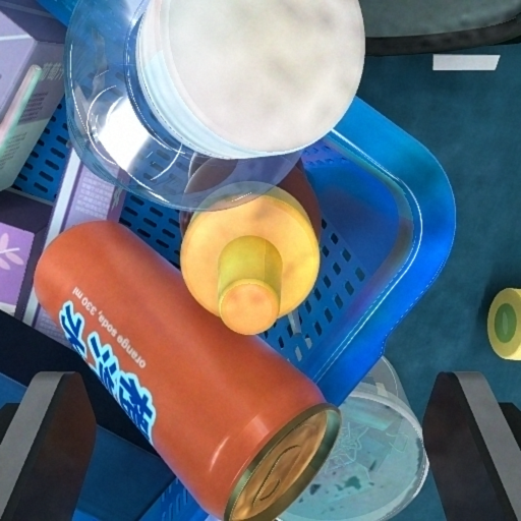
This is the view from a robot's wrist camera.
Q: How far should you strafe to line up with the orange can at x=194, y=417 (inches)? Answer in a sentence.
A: It's 0.8 inches to the left.
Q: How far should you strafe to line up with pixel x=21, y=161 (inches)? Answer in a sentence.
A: It's 4.9 inches to the left.
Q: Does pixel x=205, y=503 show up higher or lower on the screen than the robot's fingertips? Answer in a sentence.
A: In the frame, pixel x=205, y=503 appears lower than the robot's fingertips.
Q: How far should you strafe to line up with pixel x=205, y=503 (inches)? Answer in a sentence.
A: It's 0.7 inches to the left.
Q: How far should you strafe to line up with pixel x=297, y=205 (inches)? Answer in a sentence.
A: It's 0.4 inches to the right.
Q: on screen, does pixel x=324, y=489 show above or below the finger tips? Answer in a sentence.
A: Pixel x=324, y=489 appears below the finger tips in the 2D image.
